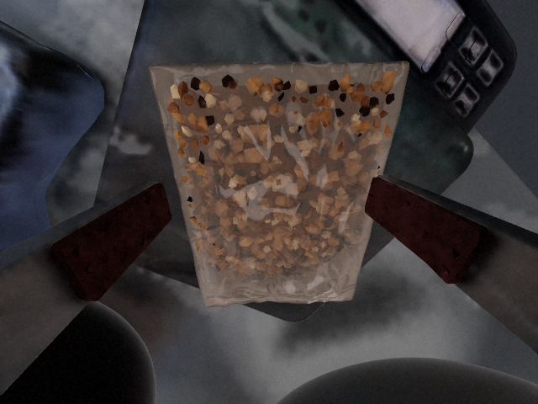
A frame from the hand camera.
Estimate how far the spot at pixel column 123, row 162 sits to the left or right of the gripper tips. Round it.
left: 8 cm

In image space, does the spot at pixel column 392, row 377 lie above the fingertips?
no

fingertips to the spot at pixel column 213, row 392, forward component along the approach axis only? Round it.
~8 cm

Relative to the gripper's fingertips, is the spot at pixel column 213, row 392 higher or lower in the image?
lower

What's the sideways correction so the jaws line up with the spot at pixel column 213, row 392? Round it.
left: 10 cm

